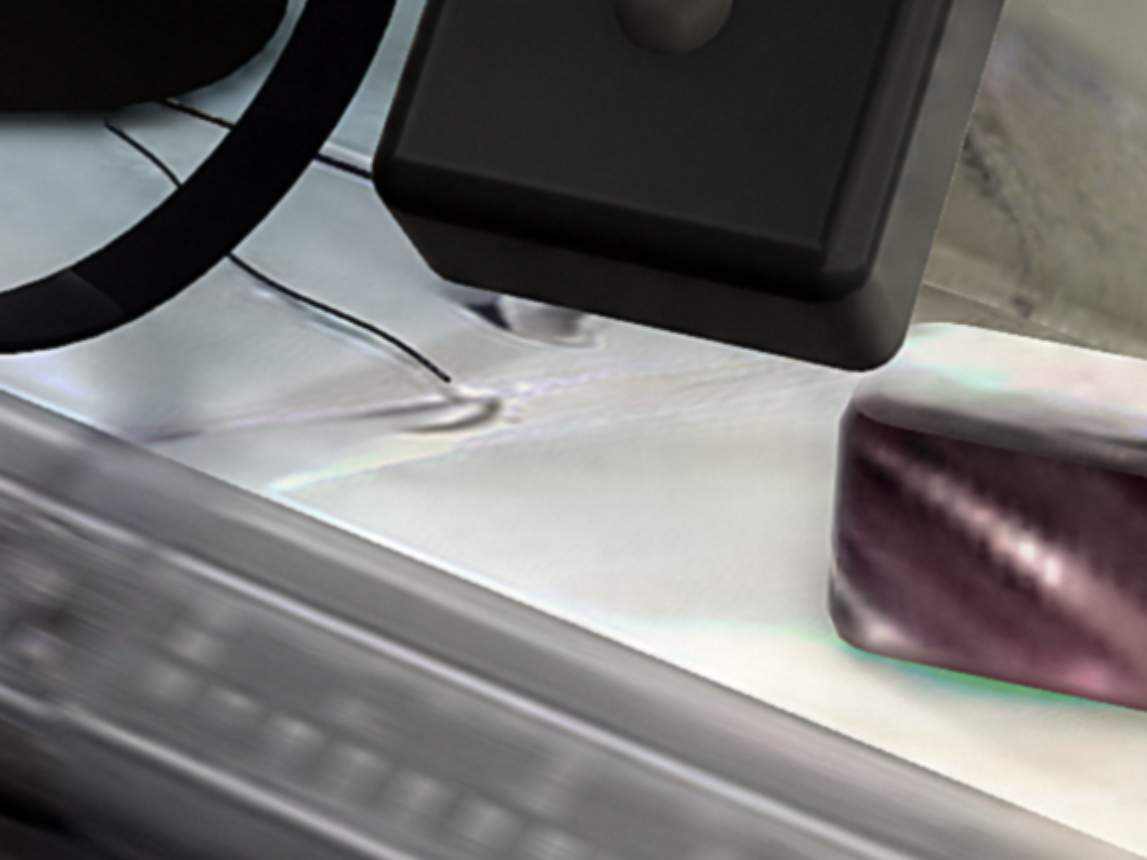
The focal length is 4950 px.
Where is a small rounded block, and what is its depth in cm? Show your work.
Location: (1098, 456)
Opposite edges: (1015, 684), (1081, 348)
Span in pixels = sqrt((1081 - 1015)**2 + (684 - 348)**2) = 342 px
Real span ~ 4.0 cm
Depth = focal length * real span / span in pixels = 4950 * 4.0 / 342 = 57.9 cm
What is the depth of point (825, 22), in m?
0.387
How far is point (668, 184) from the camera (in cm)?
38.4
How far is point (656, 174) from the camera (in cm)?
38.5
